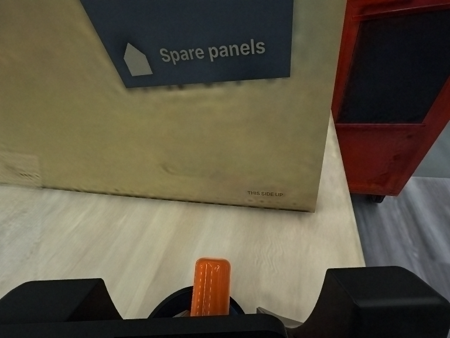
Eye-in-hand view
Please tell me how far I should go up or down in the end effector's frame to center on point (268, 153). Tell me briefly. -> Target offset 0.092 meters up.
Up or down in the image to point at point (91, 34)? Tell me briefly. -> Up, as the camera sees it.
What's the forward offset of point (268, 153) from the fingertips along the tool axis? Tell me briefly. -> Point (268, 153): 0.102 meters.
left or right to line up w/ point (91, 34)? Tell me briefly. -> Left, no doubt.
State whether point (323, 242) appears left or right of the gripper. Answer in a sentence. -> It's right for point (323, 242).
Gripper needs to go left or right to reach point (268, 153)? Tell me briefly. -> Hmm, right.
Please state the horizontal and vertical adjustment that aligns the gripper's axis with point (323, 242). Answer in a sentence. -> Move 0.121 meters right and 0.015 meters down.
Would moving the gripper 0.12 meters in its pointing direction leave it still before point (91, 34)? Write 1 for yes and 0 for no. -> 0
